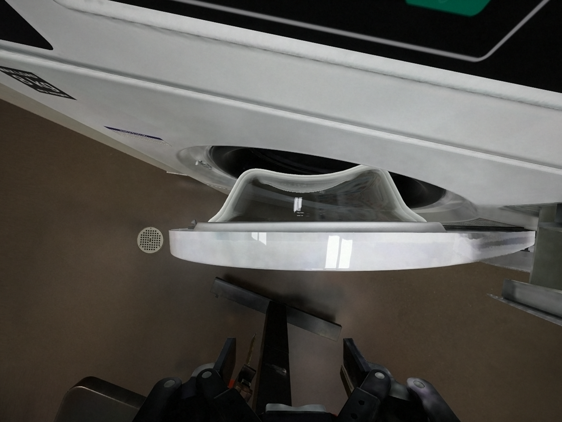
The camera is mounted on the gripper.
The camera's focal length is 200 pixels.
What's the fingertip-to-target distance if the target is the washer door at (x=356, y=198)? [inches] Approximately 7.2 inches
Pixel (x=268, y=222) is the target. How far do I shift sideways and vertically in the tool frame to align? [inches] 0.8 inches to the left; 4.0 inches up
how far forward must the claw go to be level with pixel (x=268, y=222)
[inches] Approximately 1.8 inches
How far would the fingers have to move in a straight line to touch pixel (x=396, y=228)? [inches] Approximately 6.2 inches
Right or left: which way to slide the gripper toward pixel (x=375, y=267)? Right
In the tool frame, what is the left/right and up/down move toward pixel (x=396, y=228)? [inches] 4.7 inches to the right; 3.7 inches up
